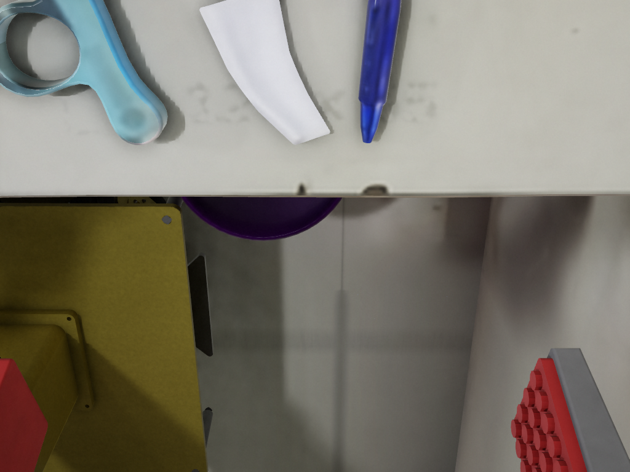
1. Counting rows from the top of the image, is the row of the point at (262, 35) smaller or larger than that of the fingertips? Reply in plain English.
The row number is smaller for the point at (262, 35).
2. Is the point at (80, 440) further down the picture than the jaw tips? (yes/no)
Yes.
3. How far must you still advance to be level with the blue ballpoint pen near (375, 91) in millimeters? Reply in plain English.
Still 152 millimetres.
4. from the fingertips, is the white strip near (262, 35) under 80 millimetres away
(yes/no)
No.
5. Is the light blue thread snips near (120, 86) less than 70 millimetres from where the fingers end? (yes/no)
No.
